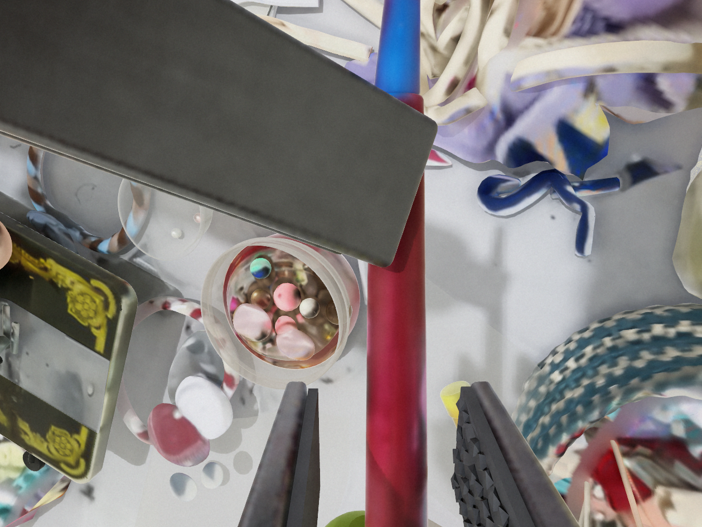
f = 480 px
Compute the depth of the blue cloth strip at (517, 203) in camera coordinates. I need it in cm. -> About 28.7 centimeters
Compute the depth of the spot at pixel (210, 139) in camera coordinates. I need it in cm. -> About 6.3 centimeters
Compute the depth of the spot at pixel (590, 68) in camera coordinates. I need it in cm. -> About 21.0 centimeters
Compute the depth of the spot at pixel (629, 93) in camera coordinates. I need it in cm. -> About 21.4 centimeters
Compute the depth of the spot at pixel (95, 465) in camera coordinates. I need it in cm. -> About 38.2 centimeters
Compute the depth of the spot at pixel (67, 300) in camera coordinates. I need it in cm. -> About 33.8 centimeters
